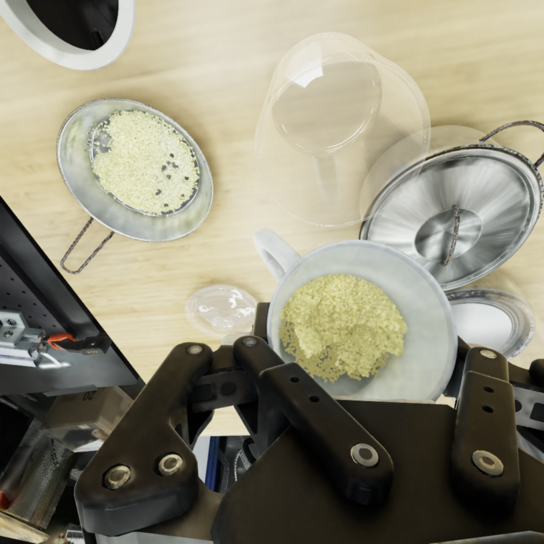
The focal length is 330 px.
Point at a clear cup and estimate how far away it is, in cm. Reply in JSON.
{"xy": [336, 146], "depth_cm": 25.4}
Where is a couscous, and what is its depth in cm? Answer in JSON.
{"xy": [176, 183], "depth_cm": 28.5}
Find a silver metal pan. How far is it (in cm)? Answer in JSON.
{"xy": [81, 188], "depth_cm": 27.7}
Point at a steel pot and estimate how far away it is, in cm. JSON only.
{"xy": [452, 137], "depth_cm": 22.1}
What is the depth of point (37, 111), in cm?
25.5
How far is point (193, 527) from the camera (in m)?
0.066
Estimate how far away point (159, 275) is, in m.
0.364
